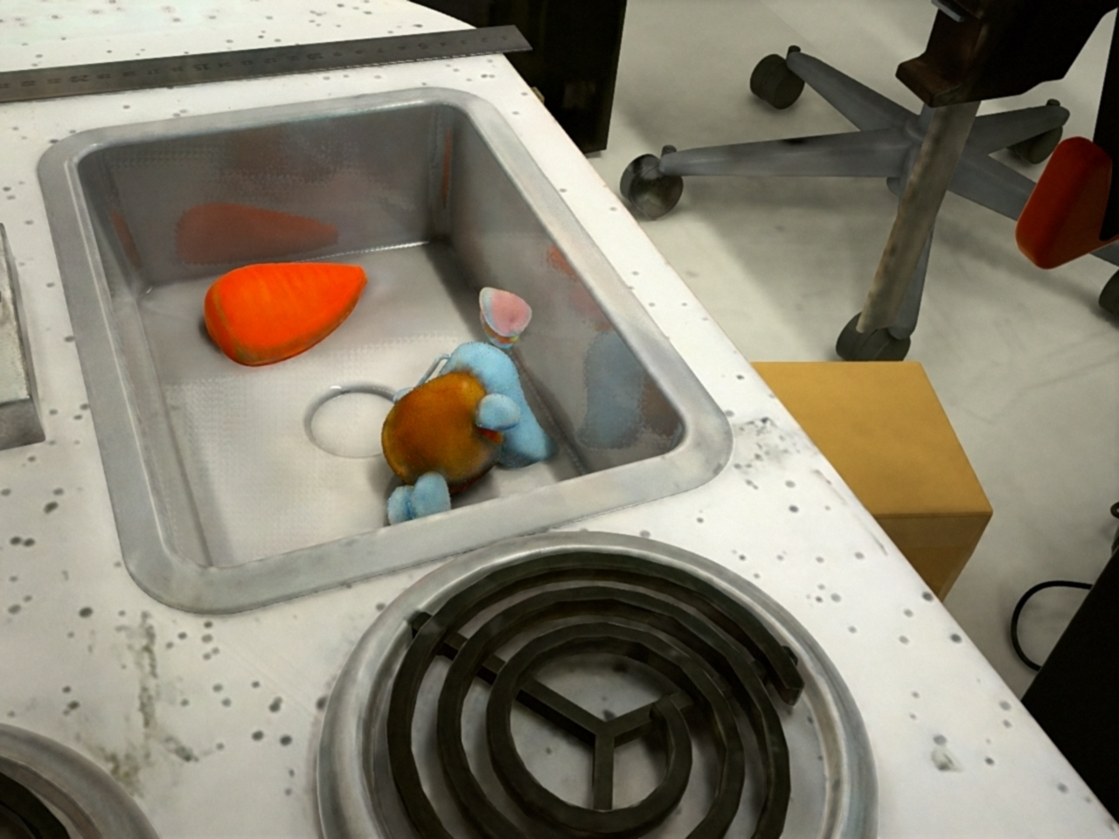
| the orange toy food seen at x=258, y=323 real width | 2 inches |
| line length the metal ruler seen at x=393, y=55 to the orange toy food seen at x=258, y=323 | 6 inches |
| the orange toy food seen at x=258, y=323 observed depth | 19 inches |
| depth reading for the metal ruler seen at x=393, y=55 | 21 inches |
